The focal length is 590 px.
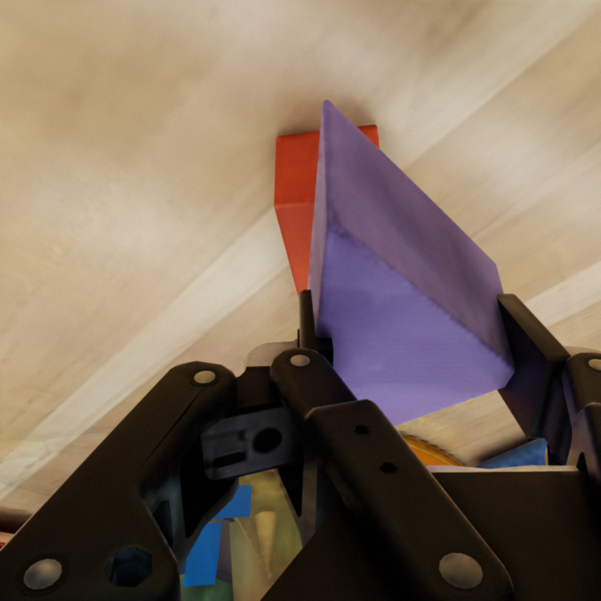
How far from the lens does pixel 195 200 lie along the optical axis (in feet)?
0.789

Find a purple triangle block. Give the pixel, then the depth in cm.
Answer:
[422,323], 12.7 cm

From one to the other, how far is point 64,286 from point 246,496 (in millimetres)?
165

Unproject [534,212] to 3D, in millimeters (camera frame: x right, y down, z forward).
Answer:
(97, -36, 245)

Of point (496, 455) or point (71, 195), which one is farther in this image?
point (496, 455)

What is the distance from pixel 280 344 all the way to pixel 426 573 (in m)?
0.073

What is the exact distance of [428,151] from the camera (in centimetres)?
22.1

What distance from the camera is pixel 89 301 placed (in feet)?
0.955

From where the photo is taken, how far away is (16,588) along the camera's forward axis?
0.068 meters

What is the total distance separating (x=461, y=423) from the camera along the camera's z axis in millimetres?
387

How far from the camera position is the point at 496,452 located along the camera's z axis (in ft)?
1.379

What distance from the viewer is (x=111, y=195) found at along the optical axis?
23.9 cm

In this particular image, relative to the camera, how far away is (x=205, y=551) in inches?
13.52

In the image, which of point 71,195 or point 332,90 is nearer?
point 332,90

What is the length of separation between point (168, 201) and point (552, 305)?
0.190 meters

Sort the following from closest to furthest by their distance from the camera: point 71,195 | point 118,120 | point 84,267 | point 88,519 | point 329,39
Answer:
point 88,519
point 329,39
point 118,120
point 71,195
point 84,267

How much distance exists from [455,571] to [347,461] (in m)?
0.022

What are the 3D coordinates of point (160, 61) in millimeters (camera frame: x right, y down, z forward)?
(-46, -78, 194)
